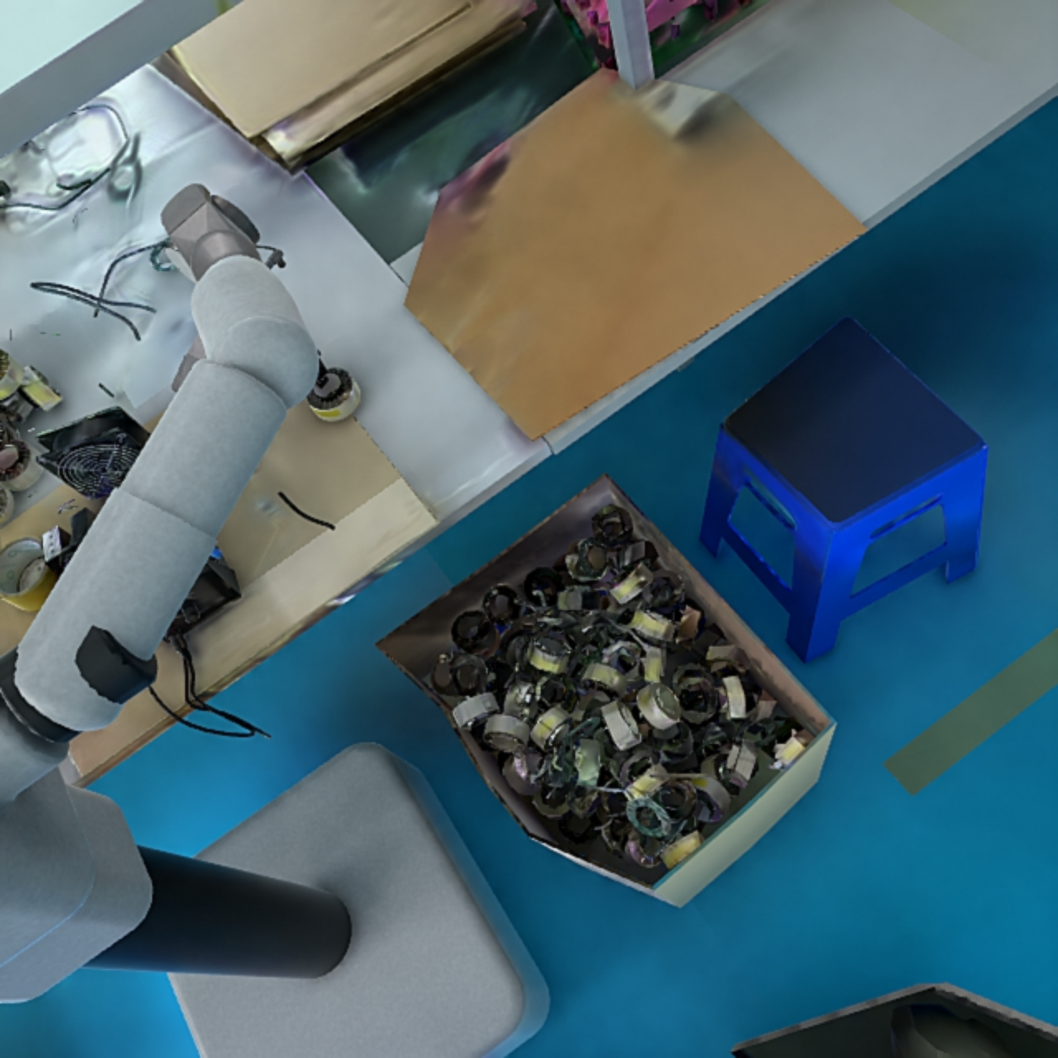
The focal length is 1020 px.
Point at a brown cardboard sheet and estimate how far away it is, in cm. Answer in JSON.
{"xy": [519, 303], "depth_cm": 136.9}
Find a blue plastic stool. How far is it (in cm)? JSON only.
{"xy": [802, 448], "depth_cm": 150.8}
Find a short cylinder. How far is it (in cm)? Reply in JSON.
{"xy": [38, 392], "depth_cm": 143.7}
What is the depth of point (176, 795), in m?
2.01
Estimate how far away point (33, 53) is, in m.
1.05
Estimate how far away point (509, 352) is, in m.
1.34
